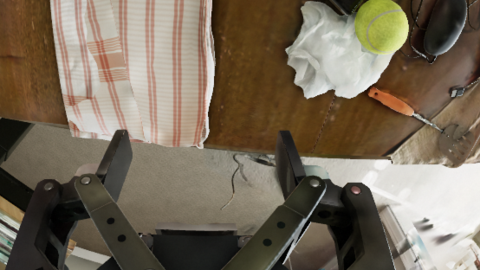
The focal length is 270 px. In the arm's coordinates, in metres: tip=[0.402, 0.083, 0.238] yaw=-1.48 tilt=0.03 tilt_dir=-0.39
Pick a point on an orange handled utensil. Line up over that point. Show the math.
Orange handled utensil: pixel (387, 99)
Where the gripper would land: (206, 50)
Gap right in the picture ≈ 0.255 m
Gap up in the picture ≈ -0.063 m
Picture right, in the arm's axes = (cos(yaw), sin(yaw)) = (cos(-1.48), sin(-1.48)) = (0.091, -0.996)
Picture up, in the arm's axes = (-sin(yaw), cos(yaw)) = (0.996, 0.091)
Move = gap right × picture right + gap up × picture up = 0.255 × (0.091, -0.996) + (-0.063) × (0.996, 0.091) = (-0.040, -0.260) m
New position = tip + move = (0.402, 0.083) + (-0.040, -0.260) = (0.362, -0.177) m
Length of the move = √((-0.040)² + (-0.260)²) = 0.263 m
Lined up to begin with (within 0.02 m)? 0.263 ≥ 0.02, so no
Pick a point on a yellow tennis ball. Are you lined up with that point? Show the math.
Yellow tennis ball: pixel (372, 20)
Where the gripper would land: (206, 50)
Gap right in the picture ≈ 0.171 m
Gap up in the picture ≈ 0.053 m
Picture right, in the arm's axes = (cos(yaw), sin(yaw)) = (cos(-1.48), sin(-1.48)) = (0.091, -0.996)
Picture up, in the arm's axes = (-sin(yaw), cos(yaw)) = (0.996, 0.091)
Move = gap right × picture right + gap up × picture up = 0.171 × (0.091, -0.996) + 0.053 × (0.996, 0.091) = (0.068, -0.165) m
New position = tip + move = (0.402, 0.083) + (0.068, -0.165) = (0.470, -0.082) m
Length of the move = √(0.068² + (-0.165)²) = 0.178 m
Lined up (within 0.02 m)? 0.178 ≥ 0.02, so no
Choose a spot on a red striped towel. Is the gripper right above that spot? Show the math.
Red striped towel: pixel (104, 18)
Where the gripper would land: (206, 50)
Gap right in the picture ≈ -0.115 m
Gap up in the picture ≈ 0.041 m
Picture right, in the arm's axes = (cos(yaw), sin(yaw)) = (cos(-1.48), sin(-1.48)) = (0.091, -0.996)
Picture up, in the arm's axes = (-sin(yaw), cos(yaw)) = (0.996, 0.091)
Move = gap right × picture right + gap up × picture up = -0.115 × (0.091, -0.996) + 0.041 × (0.996, 0.091) = (0.030, 0.118) m
New position = tip + move = (0.402, 0.083) + (0.030, 0.118) = (0.432, 0.201) m
Length of the move = √(0.030² + 0.118²) = 0.122 m
Lined up (within 0.02 m)? 0.122 ≥ 0.02, so no
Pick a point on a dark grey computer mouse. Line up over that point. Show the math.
Dark grey computer mouse: pixel (443, 23)
Where the gripper would land: (206, 50)
Gap right in the picture ≈ 0.312 m
Gap up in the picture ≈ 0.061 m
Picture right, in the arm's axes = (cos(yaw), sin(yaw)) = (cos(-1.48), sin(-1.48)) = (0.091, -0.996)
Picture up, in the arm's axes = (-sin(yaw), cos(yaw)) = (0.996, 0.091)
Move = gap right × picture right + gap up × picture up = 0.312 × (0.091, -0.996) + 0.061 × (0.996, 0.091) = (0.089, -0.305) m
New position = tip + move = (0.402, 0.083) + (0.089, -0.305) = (0.491, -0.222) m
Length of the move = √(0.089² + (-0.305)²) = 0.318 m
Lined up to begin with (within 0.02 m)? 0.318 ≥ 0.02, so no
